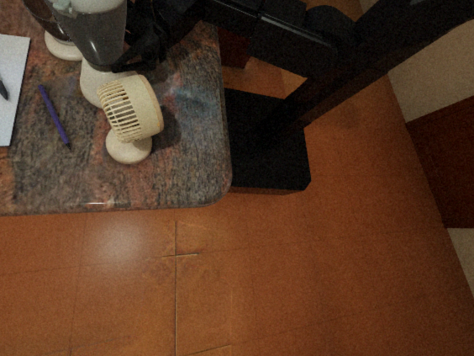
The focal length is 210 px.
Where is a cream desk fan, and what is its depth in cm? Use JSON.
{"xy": [124, 144], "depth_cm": 36.7}
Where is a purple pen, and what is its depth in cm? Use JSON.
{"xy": [61, 130], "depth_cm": 36.0}
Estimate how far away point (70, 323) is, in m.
0.930
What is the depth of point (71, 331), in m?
0.924
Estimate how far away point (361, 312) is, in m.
1.342
